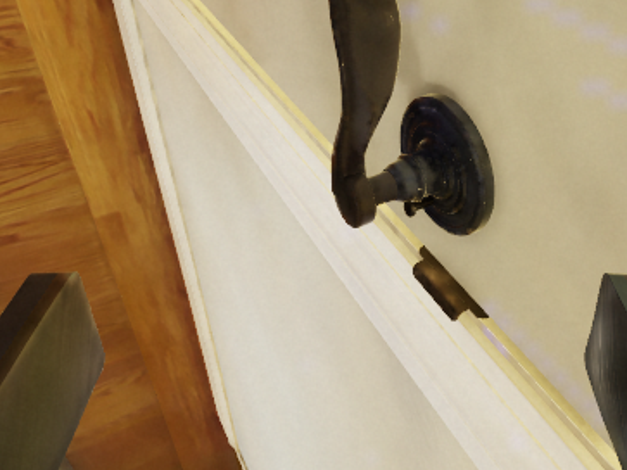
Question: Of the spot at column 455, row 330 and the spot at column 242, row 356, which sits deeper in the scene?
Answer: The spot at column 242, row 356

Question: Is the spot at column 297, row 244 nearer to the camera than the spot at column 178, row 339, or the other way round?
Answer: The spot at column 297, row 244

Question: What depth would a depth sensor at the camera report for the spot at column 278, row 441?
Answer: Around 103.7cm

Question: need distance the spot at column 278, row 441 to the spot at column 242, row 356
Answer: Around 15.3cm

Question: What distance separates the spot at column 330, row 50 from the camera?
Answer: Around 35.5cm

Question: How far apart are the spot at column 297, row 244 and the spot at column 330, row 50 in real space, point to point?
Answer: Around 22.1cm

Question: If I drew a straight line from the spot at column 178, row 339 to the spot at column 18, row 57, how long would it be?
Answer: Around 79.0cm

